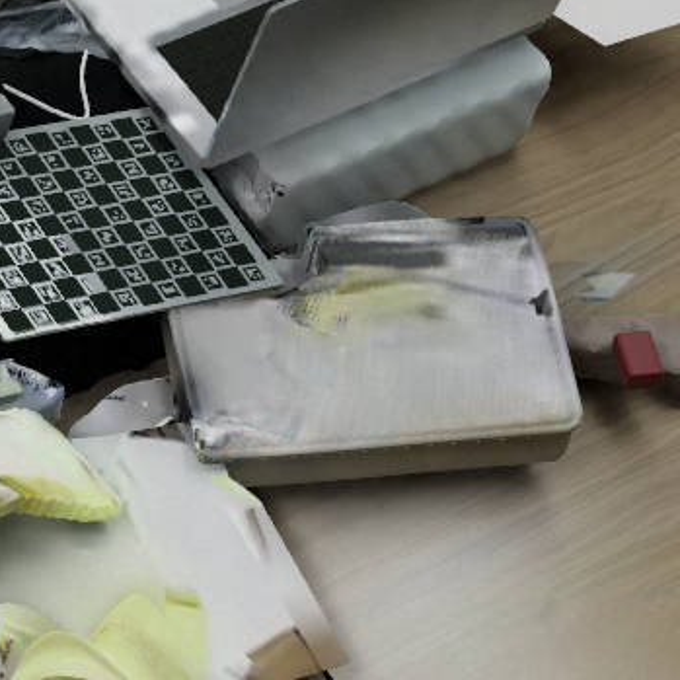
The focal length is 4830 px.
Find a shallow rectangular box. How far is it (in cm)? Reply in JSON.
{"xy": [279, 380], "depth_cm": 369.0}
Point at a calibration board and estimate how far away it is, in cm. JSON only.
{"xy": [141, 219], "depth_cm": 376.4}
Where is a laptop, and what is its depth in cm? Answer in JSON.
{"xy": [283, 43], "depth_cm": 367.1}
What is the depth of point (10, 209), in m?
3.720
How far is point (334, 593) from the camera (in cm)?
366.0
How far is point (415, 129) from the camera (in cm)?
386.6
